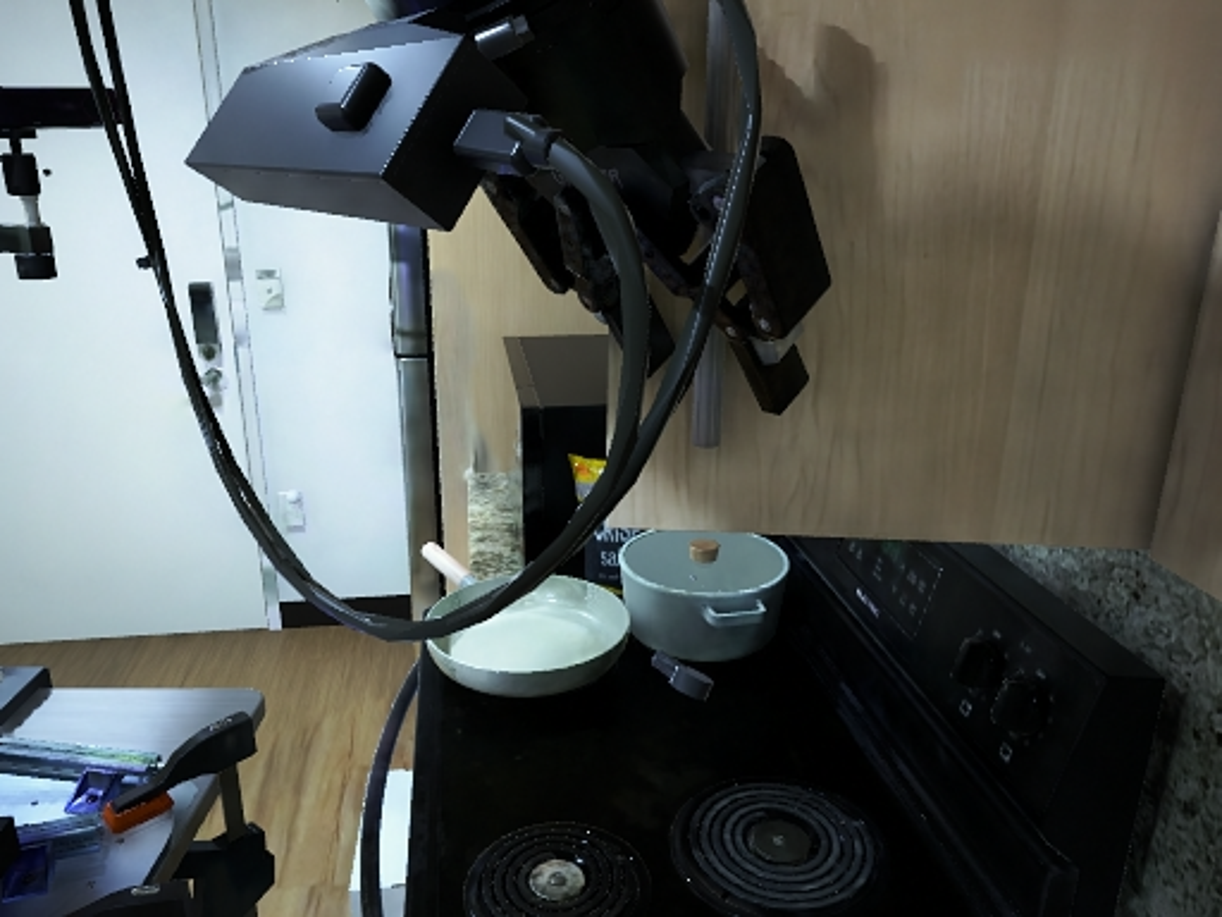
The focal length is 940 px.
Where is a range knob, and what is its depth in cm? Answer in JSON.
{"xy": [974, 662], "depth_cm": 91.4}
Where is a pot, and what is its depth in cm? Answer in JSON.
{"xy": [662, 617], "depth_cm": 129.8}
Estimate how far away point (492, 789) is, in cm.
107.6
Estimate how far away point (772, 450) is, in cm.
42.8
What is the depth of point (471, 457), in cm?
226.8
